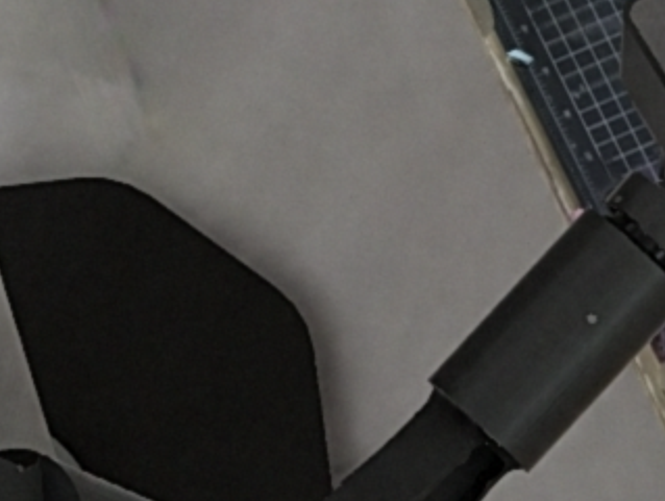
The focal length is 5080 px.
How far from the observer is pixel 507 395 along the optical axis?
2162 mm

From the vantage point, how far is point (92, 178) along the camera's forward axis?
3374 millimetres

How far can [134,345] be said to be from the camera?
131.13 inches

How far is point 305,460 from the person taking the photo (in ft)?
10.817

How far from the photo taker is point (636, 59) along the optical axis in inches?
93.42

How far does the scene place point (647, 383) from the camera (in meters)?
2.488
